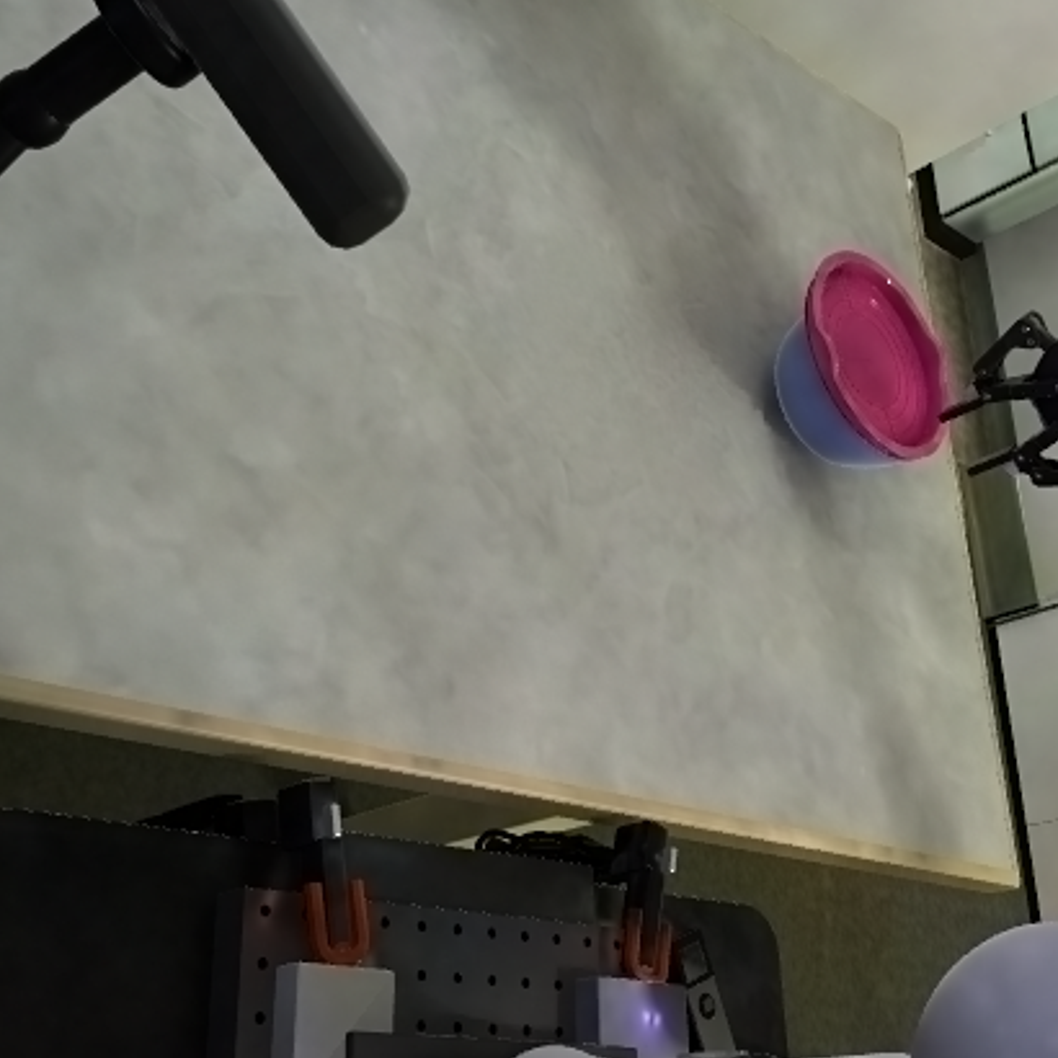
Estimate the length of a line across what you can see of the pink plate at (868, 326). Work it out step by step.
Physical span ≈ 17.7 cm
Edge pixels: (818, 265), (936, 450)
Span in the image = √((936 − 818)² + (450 − 265)²) = 219 px
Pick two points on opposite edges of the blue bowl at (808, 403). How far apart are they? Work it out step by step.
Physical span ≈ 11.7 cm
Edge pixels: (779, 347), (868, 466)
Span in the image = √((868 − 779)² + (466 − 347)²) = 149 px
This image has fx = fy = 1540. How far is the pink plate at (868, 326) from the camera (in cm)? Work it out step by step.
Depth = focal length × physical span / span in the image = 1540 × 17.7 / 219 = 124.5 cm
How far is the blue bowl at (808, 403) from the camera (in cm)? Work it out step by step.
Depth = focal length × physical span / span in the image = 1540 × 11.7 / 149 = 120.9 cm
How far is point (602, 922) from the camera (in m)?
0.960
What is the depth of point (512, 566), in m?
0.980
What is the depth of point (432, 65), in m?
1.100
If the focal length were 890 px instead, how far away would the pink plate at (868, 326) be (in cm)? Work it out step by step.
Depth = focal length × physical span / span in the image = 890 × 17.7 / 219 = 71.9 cm
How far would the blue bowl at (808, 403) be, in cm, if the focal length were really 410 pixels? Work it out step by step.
Depth = focal length × physical span / span in the image = 410 × 11.7 / 149 = 32.2 cm
